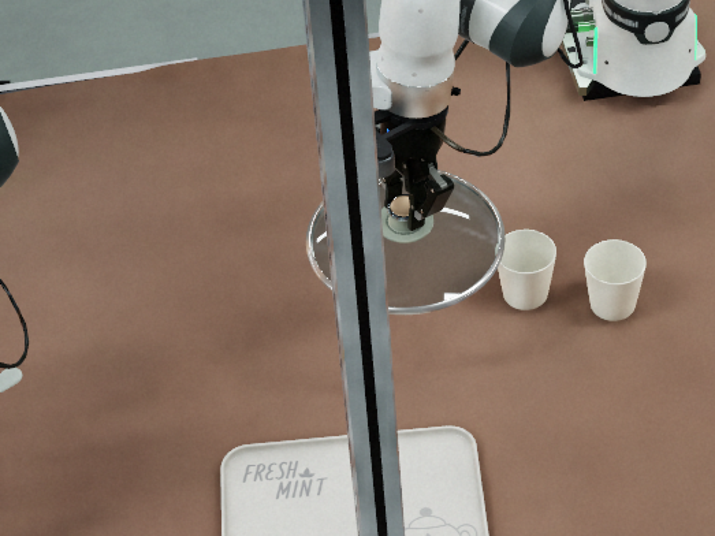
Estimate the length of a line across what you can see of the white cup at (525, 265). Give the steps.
Physical size ≈ 10.4 cm
Opposite edges: (516, 308), (534, 229)
Apparent size = √((534 − 516)² + (308 − 229)²) = 81 px
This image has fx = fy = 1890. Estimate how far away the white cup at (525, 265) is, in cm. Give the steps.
Distance = focal length × physical size / apparent size = 1890 × 10.4 / 81 = 242.7 cm
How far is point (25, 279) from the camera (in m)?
2.484
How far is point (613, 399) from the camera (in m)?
2.309
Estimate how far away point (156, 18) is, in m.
4.047
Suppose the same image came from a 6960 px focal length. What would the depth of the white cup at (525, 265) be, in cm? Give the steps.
Distance = focal length × physical size / apparent size = 6960 × 10.4 / 81 = 893.6 cm
